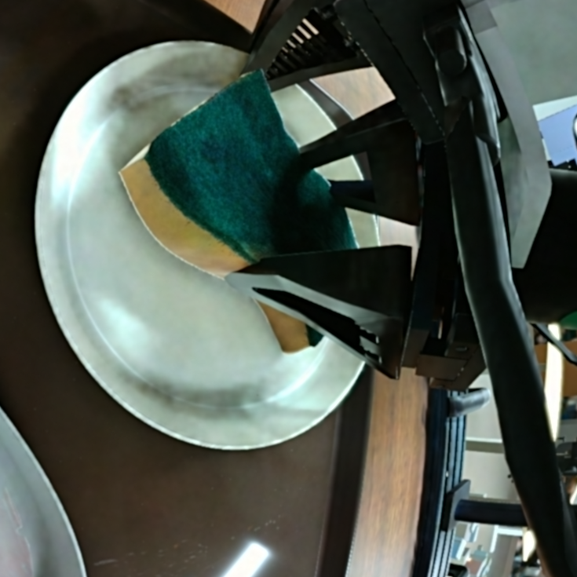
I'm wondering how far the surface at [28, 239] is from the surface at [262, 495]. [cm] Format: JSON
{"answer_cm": 15}

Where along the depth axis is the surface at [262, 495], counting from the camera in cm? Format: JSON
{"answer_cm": 15}

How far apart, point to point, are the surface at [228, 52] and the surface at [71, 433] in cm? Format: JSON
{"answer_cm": 18}

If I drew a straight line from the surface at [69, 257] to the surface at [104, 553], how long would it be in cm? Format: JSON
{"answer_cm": 12}

